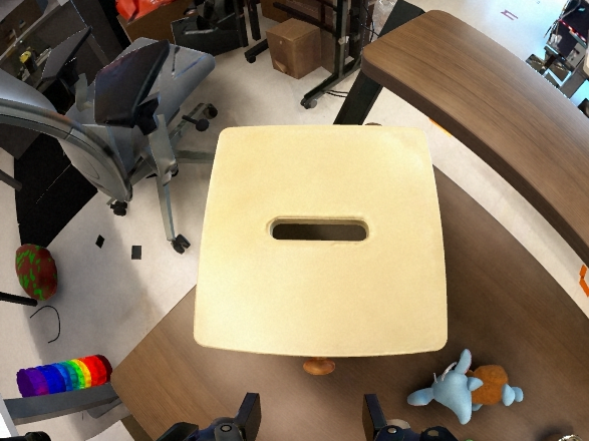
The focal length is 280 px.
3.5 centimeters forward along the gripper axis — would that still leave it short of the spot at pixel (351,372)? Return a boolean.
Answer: True
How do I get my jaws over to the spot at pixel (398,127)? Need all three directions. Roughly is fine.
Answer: The fingertips need to go 6 centimeters right, 18 centimeters up and 2 centimeters forward.
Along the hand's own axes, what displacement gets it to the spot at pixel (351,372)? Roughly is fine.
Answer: The TCP reaches the spot at pixel (351,372) after a tool-frame translation of 3 centimeters right, 2 centimeters down and 9 centimeters forward.
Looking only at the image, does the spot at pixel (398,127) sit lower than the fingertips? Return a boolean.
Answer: False.
